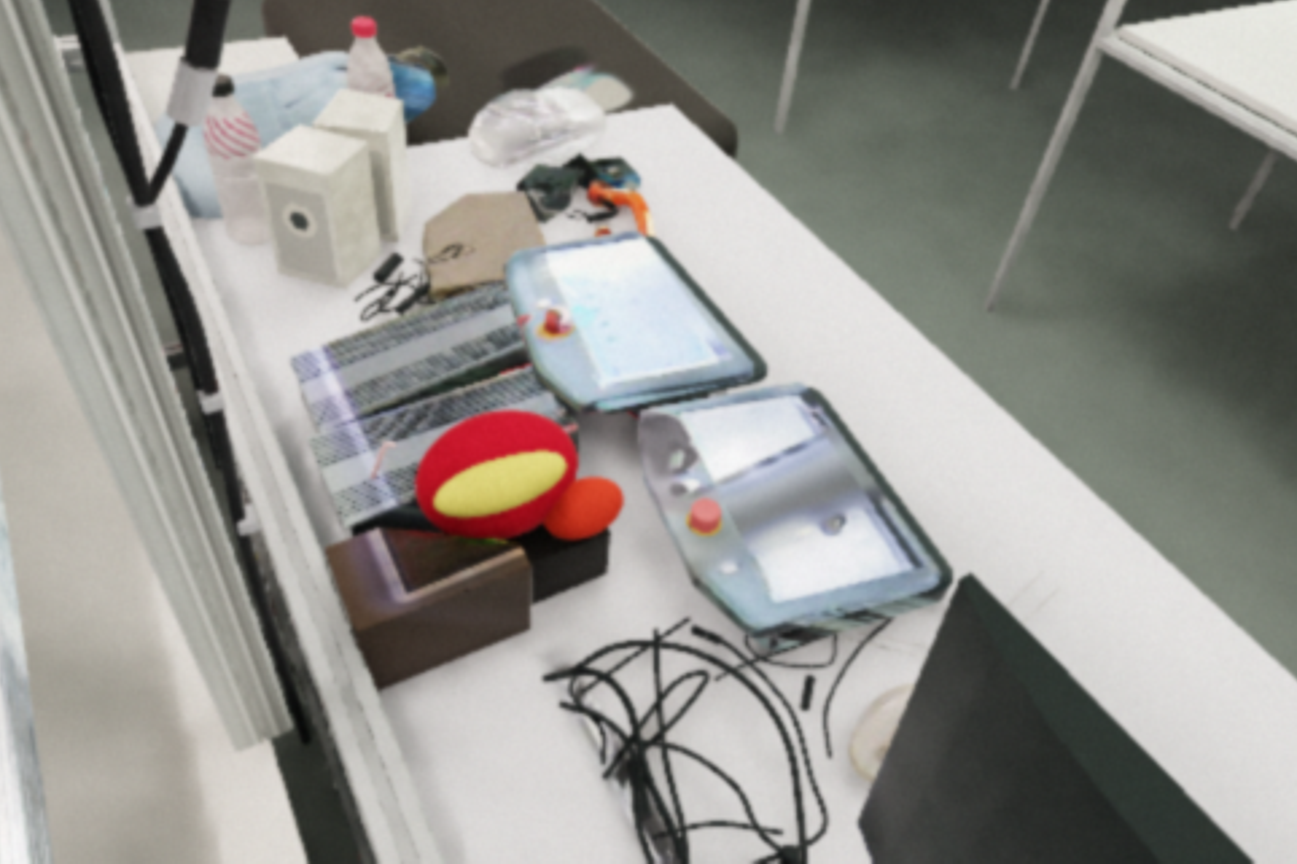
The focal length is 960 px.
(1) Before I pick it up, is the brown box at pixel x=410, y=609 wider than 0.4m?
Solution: no
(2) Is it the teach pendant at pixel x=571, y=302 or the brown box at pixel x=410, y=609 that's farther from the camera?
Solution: The teach pendant is more distant.
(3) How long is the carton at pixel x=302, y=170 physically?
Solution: It measures roughly 0.194m.
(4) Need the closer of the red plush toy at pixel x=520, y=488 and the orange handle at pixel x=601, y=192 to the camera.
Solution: the red plush toy
